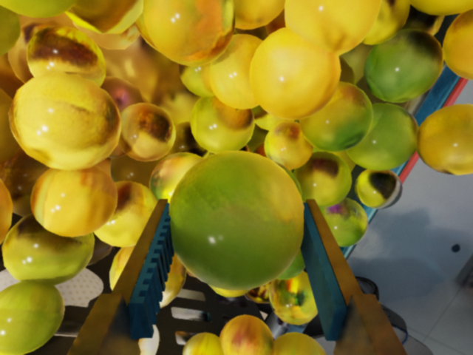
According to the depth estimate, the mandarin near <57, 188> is 14 cm from the camera.
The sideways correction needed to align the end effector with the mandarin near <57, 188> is 9 cm left.
